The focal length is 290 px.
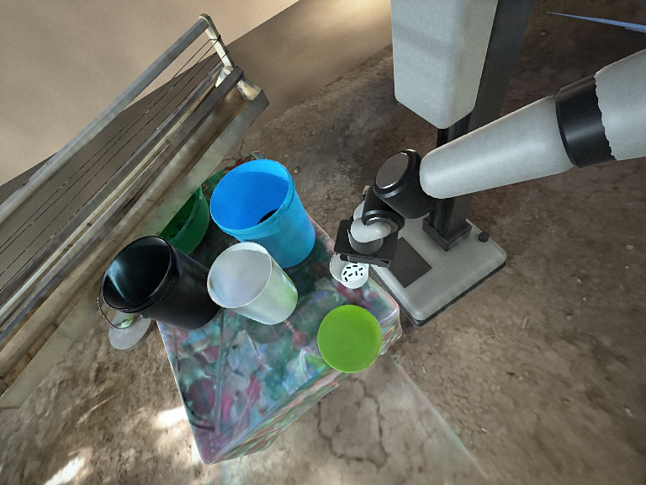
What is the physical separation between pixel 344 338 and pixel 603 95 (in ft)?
1.73

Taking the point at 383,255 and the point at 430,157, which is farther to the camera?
the point at 383,255

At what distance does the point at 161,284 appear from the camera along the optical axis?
1.821 ft

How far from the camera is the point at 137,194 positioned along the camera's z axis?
71.7 centimetres

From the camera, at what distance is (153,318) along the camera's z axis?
2.031ft

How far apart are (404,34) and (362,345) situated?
1.956 feet

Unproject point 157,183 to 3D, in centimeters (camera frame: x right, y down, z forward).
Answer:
(-45.5, -16.1, 79.6)

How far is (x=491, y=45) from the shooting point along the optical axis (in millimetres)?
545

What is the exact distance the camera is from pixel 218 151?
811mm

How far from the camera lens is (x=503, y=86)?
2.151 feet

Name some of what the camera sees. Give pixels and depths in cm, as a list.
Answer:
- black bucket (174,293): 59.0 cm
- wooden slatted structure (38,338): 68.5 cm
- lime green lid (346,350): 59.0 cm
- white tub (252,286): 70.1 cm
- blue plastic bucket (288,247): 64.9 cm
- white plastic cup (337,266): 66.3 cm

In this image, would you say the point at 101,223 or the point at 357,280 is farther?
the point at 101,223

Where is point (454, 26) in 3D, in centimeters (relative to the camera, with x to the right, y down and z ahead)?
(19.9, -32.6, 43.8)

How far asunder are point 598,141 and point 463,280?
107.6 centimetres

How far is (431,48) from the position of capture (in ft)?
1.62

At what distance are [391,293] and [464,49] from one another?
101.5 centimetres

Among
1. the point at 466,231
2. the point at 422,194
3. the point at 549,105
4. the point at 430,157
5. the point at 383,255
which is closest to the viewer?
the point at 549,105

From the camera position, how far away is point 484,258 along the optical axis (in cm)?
119.3
